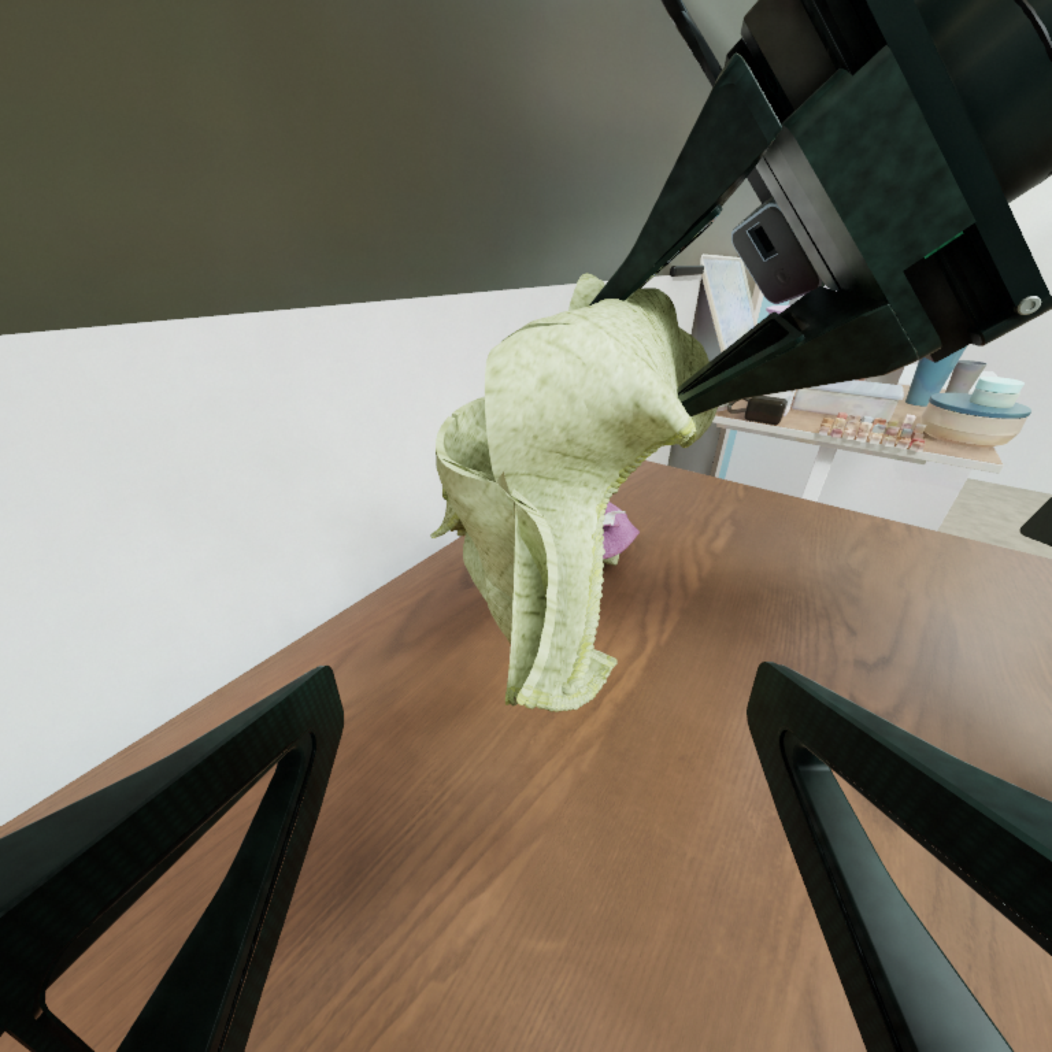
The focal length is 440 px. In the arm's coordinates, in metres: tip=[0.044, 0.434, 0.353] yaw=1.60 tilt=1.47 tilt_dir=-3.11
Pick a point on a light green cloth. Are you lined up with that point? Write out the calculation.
Light green cloth: at (548, 397)
Going straight down, the gripper lands at: (533, 1035)
Offset right in the picture ≈ 0.002 m
Offset up in the picture ≈ 0.059 m
Picture right, in the arm's axes = (cos(yaw), sin(yaw)) = (cos(1.60), sin(1.60)) = (-0.029, 1.000)
Picture up, in the arm's axes = (-sin(yaw), cos(yaw)) = (-1.000, -0.029)
Move = offset right · picture right + offset up · picture up = 0.002 · (-0.029, 1.000) + 0.059 · (-1.000, -0.029) = (-0.059, 0.000) m
New position = tip + move = (0.044, 0.434) + (-0.059, 0.000) = (-0.015, 0.434) m
Distance to move = √((-0.059)² + 0.000²) = 0.059 m
Lined up (within 0.02 m)? 0.059 ≥ 0.02, so no
